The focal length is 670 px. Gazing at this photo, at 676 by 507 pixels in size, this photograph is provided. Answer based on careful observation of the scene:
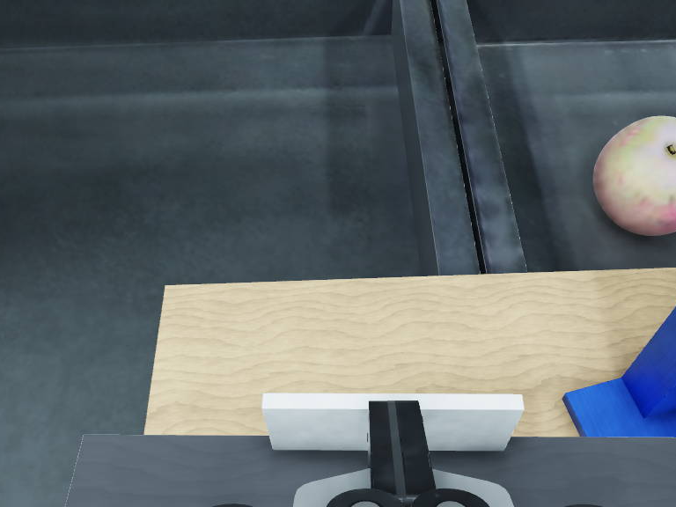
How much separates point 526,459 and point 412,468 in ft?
0.230

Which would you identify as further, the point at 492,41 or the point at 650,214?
the point at 492,41

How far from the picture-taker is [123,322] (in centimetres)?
46.3

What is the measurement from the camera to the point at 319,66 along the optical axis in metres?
0.612

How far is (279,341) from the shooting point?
0.350m

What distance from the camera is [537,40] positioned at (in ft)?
2.042

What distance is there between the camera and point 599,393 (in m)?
0.321

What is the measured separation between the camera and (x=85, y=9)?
0.603m

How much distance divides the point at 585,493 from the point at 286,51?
1.748ft

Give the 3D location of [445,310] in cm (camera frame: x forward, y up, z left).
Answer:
(35.9, -3.0, -5.8)

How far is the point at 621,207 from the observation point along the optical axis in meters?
0.461

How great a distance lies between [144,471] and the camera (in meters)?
0.172

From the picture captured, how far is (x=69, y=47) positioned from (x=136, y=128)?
0.439ft

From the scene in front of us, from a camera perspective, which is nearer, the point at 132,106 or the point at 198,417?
the point at 198,417

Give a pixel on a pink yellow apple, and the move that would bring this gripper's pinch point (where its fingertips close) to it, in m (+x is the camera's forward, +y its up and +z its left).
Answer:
[631, 171], offset (0.303, 0.096, -0.186)

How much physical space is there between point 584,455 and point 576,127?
443 mm

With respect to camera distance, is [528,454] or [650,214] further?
[650,214]

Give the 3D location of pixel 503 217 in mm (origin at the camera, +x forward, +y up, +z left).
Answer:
(419, 22, -104)
